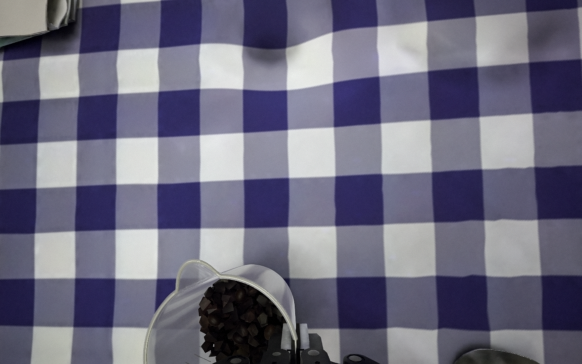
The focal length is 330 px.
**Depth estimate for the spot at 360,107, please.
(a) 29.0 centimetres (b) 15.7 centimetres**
a

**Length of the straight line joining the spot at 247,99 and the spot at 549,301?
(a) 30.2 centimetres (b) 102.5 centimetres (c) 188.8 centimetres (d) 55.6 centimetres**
a

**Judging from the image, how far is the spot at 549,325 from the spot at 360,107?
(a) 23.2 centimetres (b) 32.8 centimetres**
a

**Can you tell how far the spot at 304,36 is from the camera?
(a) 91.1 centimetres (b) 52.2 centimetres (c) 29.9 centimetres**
c

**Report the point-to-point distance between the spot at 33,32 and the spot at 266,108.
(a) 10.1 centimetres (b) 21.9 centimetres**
b

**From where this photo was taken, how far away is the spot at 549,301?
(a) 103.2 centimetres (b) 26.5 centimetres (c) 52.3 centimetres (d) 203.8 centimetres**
b

